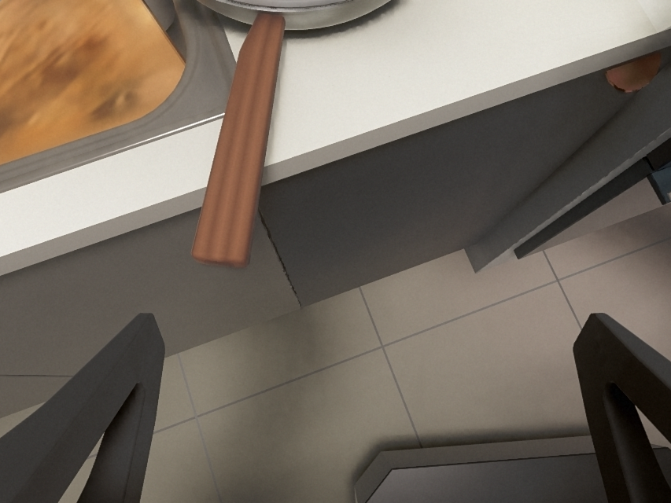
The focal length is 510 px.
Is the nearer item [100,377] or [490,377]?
[100,377]

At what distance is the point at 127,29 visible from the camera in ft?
1.475

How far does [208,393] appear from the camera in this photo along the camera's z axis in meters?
1.147

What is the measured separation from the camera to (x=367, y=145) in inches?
14.81

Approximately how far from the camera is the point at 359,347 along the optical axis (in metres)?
1.173

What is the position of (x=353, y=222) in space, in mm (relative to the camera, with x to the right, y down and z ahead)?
(22, -35, 607)

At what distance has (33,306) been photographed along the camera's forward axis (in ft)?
1.587

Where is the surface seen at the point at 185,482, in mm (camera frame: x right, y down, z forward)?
(-328, 505, 1100)

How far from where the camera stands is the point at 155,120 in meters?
0.364

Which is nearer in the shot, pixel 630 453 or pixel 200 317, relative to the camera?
pixel 630 453

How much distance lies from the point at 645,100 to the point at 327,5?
0.393 m

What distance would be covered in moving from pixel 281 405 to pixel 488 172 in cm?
75.3

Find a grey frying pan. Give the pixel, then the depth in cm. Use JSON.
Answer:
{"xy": [230, 231], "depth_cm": 26.0}

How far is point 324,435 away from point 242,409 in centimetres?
19.3

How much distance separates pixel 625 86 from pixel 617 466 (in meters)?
0.442

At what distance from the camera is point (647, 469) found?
4.09 inches

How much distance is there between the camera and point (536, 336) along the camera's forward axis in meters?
1.181
